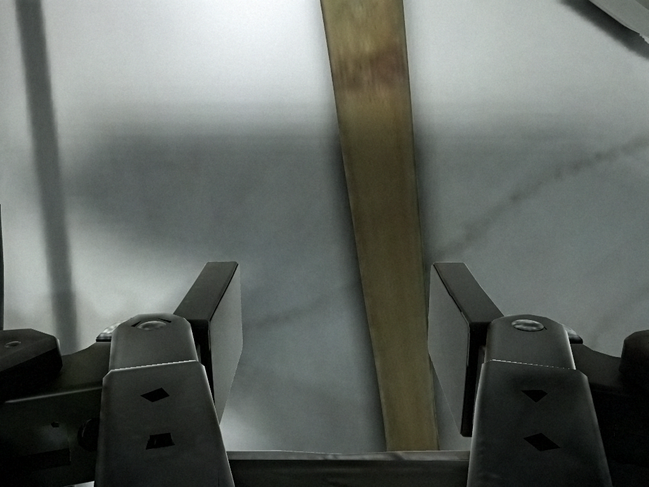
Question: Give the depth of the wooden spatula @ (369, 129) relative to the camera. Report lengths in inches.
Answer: The wooden spatula @ (369, 129) sits about 7.8 inches away.

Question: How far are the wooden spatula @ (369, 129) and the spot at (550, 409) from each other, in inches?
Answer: Around 5.7 inches, point to point.

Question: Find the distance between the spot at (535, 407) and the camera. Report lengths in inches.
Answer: It's roughly 2.5 inches from the lens.

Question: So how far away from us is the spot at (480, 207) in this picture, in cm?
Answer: 21.5 centimeters or so.

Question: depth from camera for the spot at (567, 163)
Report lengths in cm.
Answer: The depth is 21.2 centimeters.

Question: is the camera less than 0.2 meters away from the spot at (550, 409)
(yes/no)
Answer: yes

